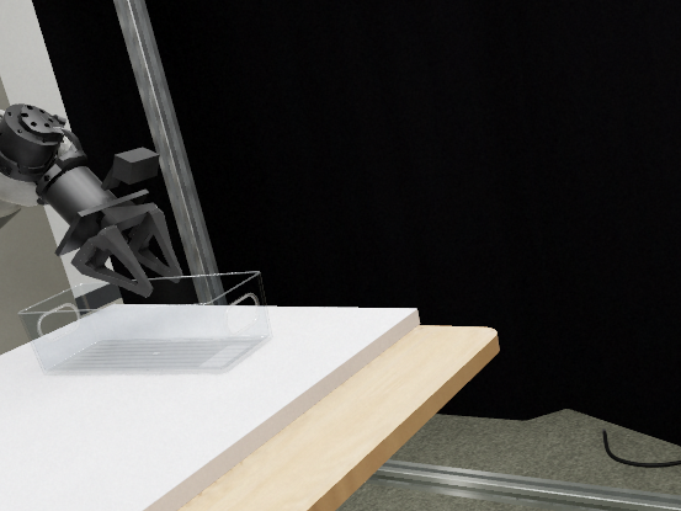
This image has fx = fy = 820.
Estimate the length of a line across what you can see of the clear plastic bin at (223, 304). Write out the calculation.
Actual span ~ 26.3 cm
Edges: (27, 337), (269, 320)
Span in pixels = sqrt((269 - 27)**2 + (337 - 320)**2) = 243 px
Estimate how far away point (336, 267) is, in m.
2.17
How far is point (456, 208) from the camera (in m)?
1.92
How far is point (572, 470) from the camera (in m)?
1.79
